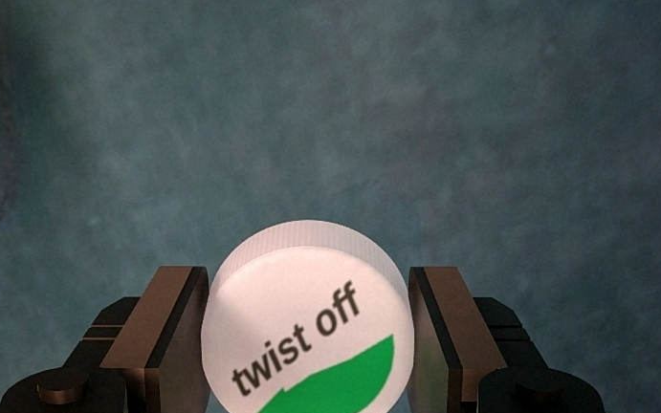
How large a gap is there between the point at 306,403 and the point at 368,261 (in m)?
0.024

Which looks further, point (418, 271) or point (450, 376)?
point (418, 271)

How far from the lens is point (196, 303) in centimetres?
11.4

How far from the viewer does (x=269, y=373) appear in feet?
0.390

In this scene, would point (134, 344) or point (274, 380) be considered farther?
point (274, 380)

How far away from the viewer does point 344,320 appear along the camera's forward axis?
117mm

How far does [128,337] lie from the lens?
95mm

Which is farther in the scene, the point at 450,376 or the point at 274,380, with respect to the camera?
the point at 274,380

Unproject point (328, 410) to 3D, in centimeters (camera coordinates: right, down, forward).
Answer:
(0.0, 3.1, 12.1)

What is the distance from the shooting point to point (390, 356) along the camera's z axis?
118 mm

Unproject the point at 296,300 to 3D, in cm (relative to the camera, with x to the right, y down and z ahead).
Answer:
(-0.5, 1.4, 11.6)

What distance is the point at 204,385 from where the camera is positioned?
121 mm

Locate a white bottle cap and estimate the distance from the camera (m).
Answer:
(330, 322), 0.117 m

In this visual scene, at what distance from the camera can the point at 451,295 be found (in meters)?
0.109

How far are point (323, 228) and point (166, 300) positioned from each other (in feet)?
0.091

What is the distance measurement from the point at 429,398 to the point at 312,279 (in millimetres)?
24

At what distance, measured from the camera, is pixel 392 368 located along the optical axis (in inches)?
4.68

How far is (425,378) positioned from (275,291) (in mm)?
25
